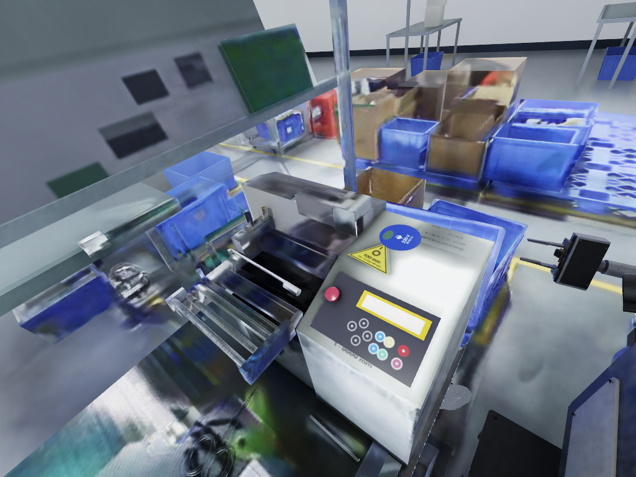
does the camera sit more than 130 cm from the long grey bar near (314, 418)
Answer:
no
checking depth order, point (422, 187) or point (392, 289) nearer the camera?
Answer:
point (392, 289)
quick check: point (236, 254) or point (49, 240) closer to cam?
Answer:
point (236, 254)
Estimate the distance between the camera and point (378, 408).
Answer:
about 41.2 cm
closer to camera: the white machine near (306, 282) or point (210, 270)?
Answer:
the white machine near (306, 282)
Work out how far point (392, 289) is from the white machine near (306, 282).
Answer:
about 19.3 cm
